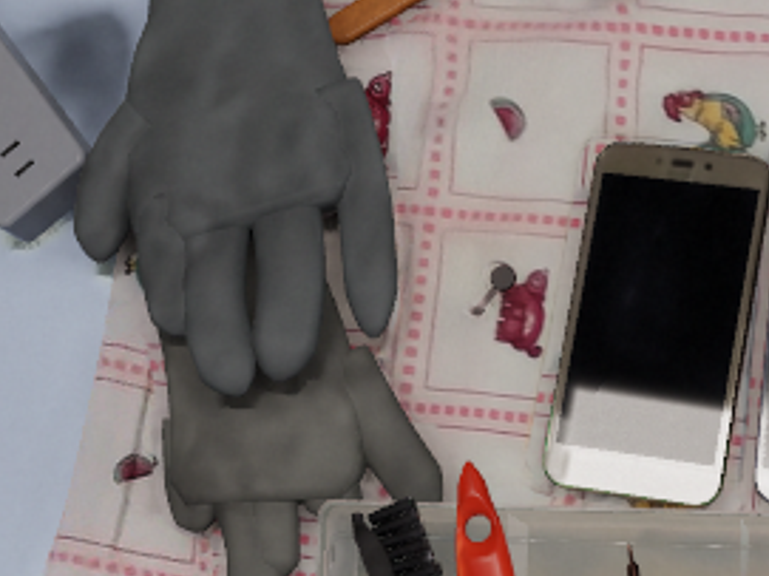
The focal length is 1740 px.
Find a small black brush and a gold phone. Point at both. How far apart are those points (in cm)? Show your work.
Small black brush: at (381, 574), depth ~ 66.7 cm
Gold phone: at (656, 364), depth ~ 71.2 cm
Offset across the image ~ 13.8 cm
Depth offset = 71.2 - 66.7 = 4.5 cm
Distance = sqrt(offset across the image**2 + depth offset**2) = sqrt(13.8**2 + 4.5**2) = 14.5 cm
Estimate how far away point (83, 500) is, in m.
0.765
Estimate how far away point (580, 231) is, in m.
0.738
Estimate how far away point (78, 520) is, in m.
0.764
